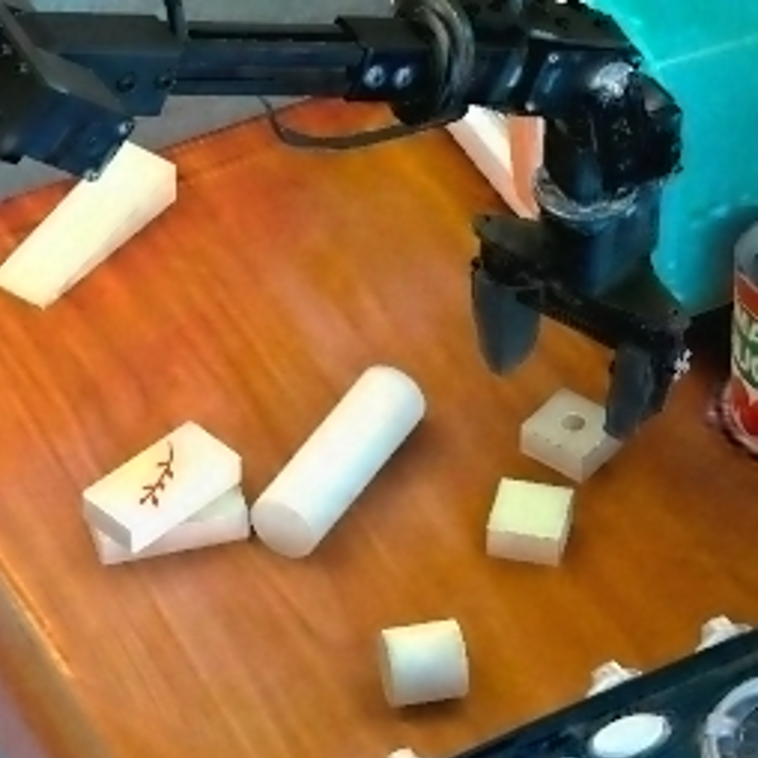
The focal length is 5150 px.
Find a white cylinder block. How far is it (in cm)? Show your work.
Location: (311, 505)
Edge pixels: (310, 438), (366, 485)
Span in the image = sqrt((366 - 310)**2 + (485 - 438)**2) = 73 px
True span ~ 2.9 cm
Depth = focal length * true span / span in the image = 5150 * 2.9 / 73 = 204.6 cm
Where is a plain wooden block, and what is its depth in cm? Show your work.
Location: (538, 517)
Edge pixels: (489, 515), (569, 528)
Span in the image = sqrt((569 - 489)**2 + (528 - 515)**2) = 81 px
True span ~ 3.2 cm
Depth = focal length * true span / span in the image = 5150 * 3.2 / 81 = 203.5 cm
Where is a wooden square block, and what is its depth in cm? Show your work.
Location: (565, 419)
Edge pixels: (540, 407), (599, 466)
Span in the image = sqrt((599 - 540)**2 + (466 - 407)**2) = 83 px
True span ~ 3.5 cm
Depth = focal length * true span / span in the image = 5150 * 3.5 / 83 = 217.2 cm
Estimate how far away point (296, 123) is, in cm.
225.2
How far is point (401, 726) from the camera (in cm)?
199.3
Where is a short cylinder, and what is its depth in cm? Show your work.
Location: (425, 646)
Edge pixels: (379, 669), (465, 656)
Span in the image = sqrt((465 - 379)**2 + (669 - 656)**2) = 87 px
True span ~ 3.4 cm
Depth = focal length * true span / span in the image = 5150 * 3.4 / 87 = 201.3 cm
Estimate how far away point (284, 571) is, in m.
2.058
